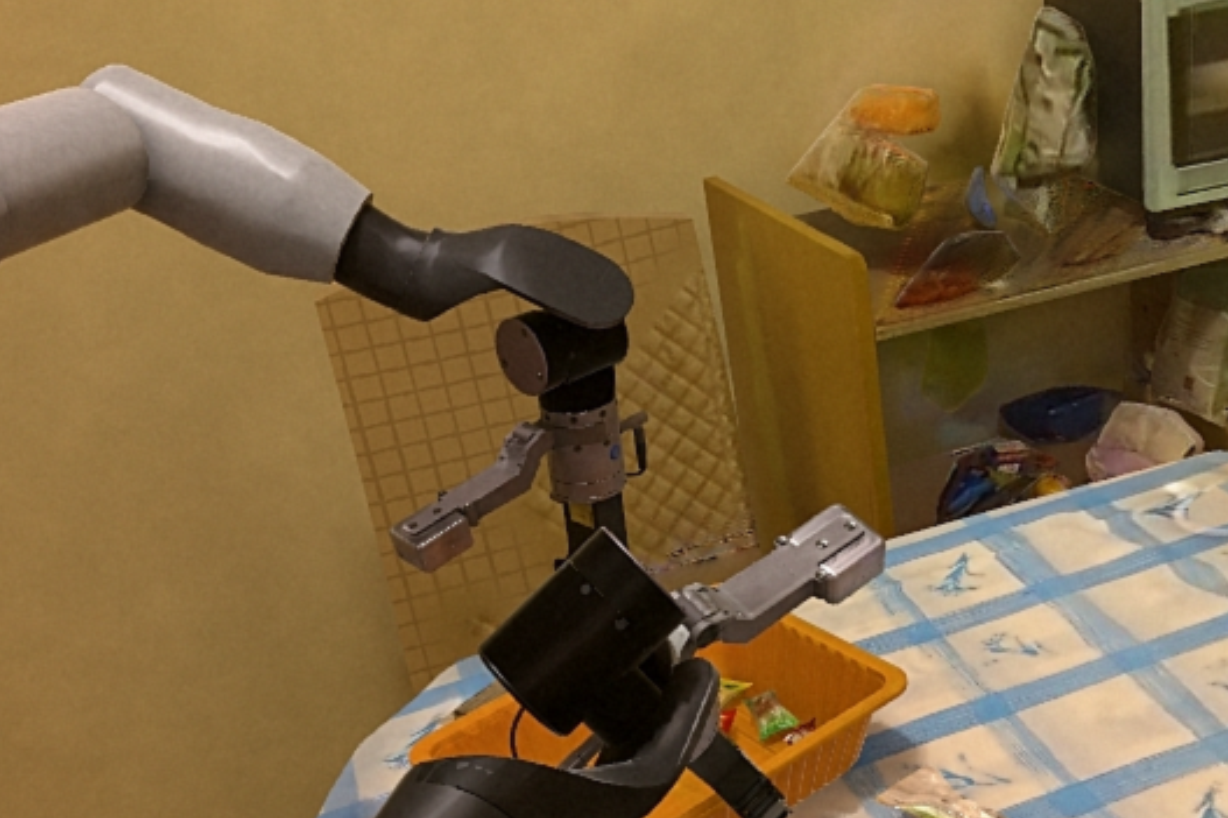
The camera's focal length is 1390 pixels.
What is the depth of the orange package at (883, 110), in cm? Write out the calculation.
True size: about 12.6 cm
Endpoints: (844, 107), (941, 115)
Apparent size = sqrt((941 - 844)^2 + (115 - 107)^2) = 97 px
Depth = focal length * true size / apparent size = 1390 * 12.6 / 97 = 180.6 cm
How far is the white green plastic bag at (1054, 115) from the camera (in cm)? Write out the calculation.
True size: about 25.3 cm
Endpoints: (1025, 211), (1081, 27)
Apparent size = sqrt((1081 - 1025)^2 + (211 - 27)^2) = 192 px
Depth = focal length * true size / apparent size = 1390 * 25.3 / 192 = 183.2 cm
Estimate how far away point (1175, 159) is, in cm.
174.0
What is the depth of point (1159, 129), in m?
1.719
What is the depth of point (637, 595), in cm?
60.9
